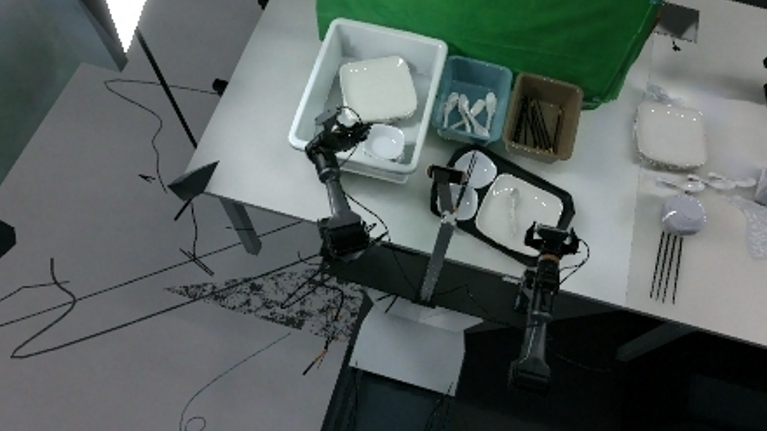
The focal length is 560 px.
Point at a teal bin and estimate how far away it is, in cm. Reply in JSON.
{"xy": [485, 81], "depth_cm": 196.2}
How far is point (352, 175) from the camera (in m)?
1.81
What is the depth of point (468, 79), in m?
1.97
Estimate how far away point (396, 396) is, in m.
1.59
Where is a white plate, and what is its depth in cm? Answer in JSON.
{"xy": [495, 218], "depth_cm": 177.3}
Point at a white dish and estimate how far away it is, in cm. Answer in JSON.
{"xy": [682, 212], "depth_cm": 176.7}
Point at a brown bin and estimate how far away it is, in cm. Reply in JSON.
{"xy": [565, 140], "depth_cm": 185.8}
